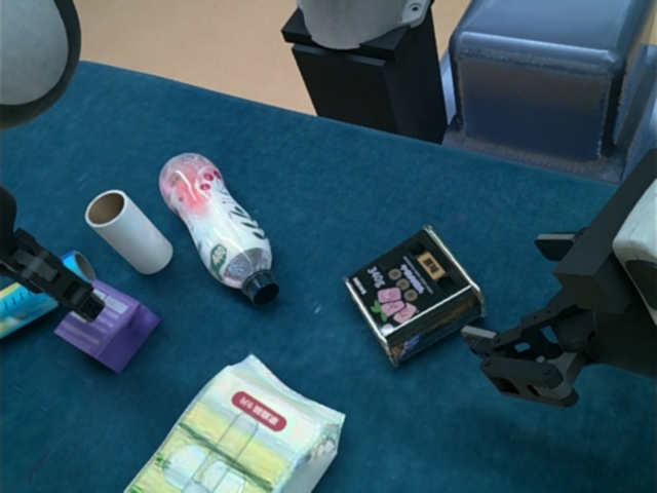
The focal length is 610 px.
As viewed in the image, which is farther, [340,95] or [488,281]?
[340,95]

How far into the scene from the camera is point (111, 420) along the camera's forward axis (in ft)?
1.975

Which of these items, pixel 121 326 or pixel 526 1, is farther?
pixel 526 1

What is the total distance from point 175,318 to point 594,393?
407 mm

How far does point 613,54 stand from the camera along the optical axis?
65.6 centimetres

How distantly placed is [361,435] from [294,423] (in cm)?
7.9

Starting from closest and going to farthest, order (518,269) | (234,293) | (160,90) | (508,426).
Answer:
(508,426)
(518,269)
(234,293)
(160,90)

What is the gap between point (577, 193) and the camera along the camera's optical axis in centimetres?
59.8

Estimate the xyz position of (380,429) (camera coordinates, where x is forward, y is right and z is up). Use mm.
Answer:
(529, 45, -158)

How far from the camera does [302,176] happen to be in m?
0.702

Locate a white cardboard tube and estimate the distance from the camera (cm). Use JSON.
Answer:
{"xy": [113, 210], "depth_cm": 64.8}

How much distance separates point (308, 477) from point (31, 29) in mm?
371

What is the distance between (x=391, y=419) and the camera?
20.90 inches

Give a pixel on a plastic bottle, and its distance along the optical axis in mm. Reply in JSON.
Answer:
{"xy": [222, 218], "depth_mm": 613}

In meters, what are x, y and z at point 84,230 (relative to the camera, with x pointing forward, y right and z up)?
(0.748, -0.297, 0.019)

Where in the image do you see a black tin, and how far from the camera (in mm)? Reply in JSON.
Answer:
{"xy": [425, 295], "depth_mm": 529}

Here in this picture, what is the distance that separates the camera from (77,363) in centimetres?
64.8

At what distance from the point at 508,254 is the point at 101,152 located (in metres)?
0.543

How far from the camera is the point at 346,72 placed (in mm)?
810

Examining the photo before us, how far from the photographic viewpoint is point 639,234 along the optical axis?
0.848 feet
